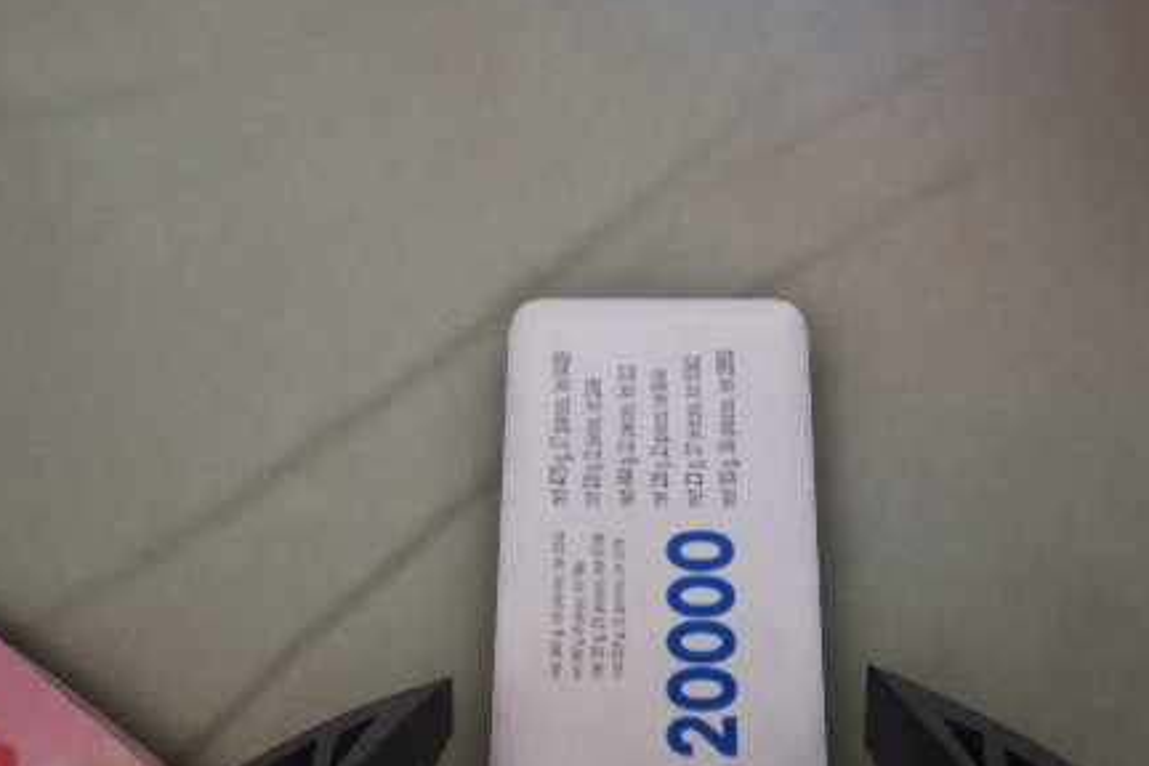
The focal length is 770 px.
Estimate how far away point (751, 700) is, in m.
0.151
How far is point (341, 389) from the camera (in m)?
0.193
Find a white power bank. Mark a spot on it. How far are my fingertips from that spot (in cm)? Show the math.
Where the fingertips would meet: at (657, 704), depth ≈ 14.0 cm
White power bank: at (684, 416), depth ≈ 16.4 cm
Forward = object depth − fingertip depth = 16.4 − 14.0 = 2.4 cm
Right of the fingertips ≈ 0.6 cm
Down from the fingertips ≈ -4.9 cm
Straight-line distance = √(forward² + right² + down²) = √(2.4² + 0.6² + (-4.9)²) = 5.5 cm
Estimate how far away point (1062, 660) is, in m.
0.178
